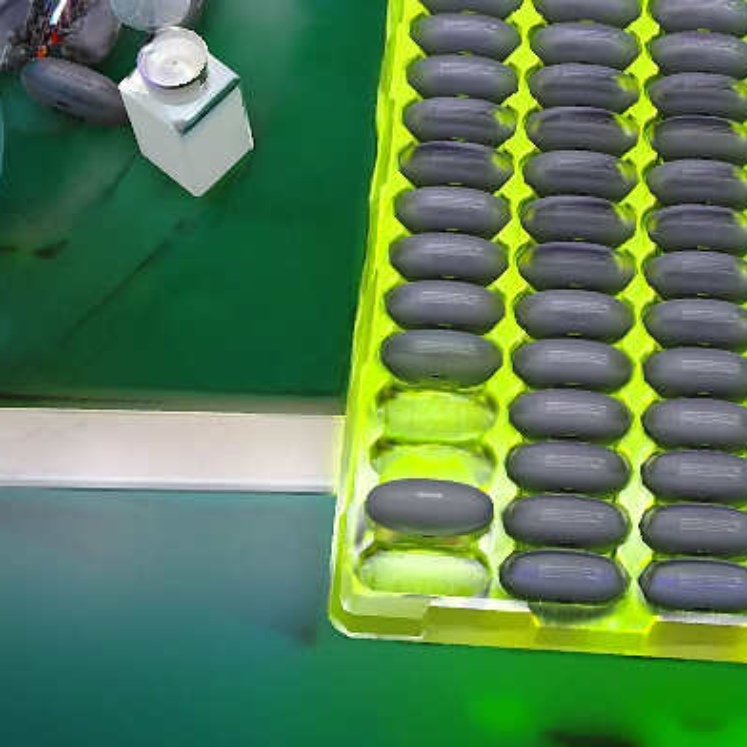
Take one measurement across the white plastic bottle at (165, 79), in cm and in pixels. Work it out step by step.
Actual span ≈ 5.7 cm
Opposite edges: (122, 94), (217, 61)
Apparent span = sqrt((217 - 122)^2 + (94 - 61)^2) = 101 px
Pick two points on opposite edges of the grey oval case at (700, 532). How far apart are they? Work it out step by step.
Actual span ≈ 2.9 cm
Opposite edges: (700, 556), (702, 503)
Apparent span = sqrt((702 - 700)^2 + (556 - 503)^2) = 53 px
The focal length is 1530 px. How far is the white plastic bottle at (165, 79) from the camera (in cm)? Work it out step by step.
Distance from the camera = focal length * actual span / apparent span = 1530 * 5.7 / 101 = 86.3 cm
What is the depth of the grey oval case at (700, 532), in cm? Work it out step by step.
Distance from the camera = focal length * actual span / apparent span = 1530 * 2.9 / 53 = 83.7 cm
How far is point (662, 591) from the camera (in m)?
0.821
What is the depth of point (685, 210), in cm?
91.1
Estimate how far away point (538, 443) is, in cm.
85.1
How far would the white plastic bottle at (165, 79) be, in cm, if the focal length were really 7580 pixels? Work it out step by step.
Distance from the camera = focal length * actual span / apparent span = 7580 * 5.7 / 101 = 427.8 cm
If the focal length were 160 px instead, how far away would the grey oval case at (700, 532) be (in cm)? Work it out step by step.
Distance from the camera = focal length * actual span / apparent span = 160 * 2.9 / 53 = 8.8 cm
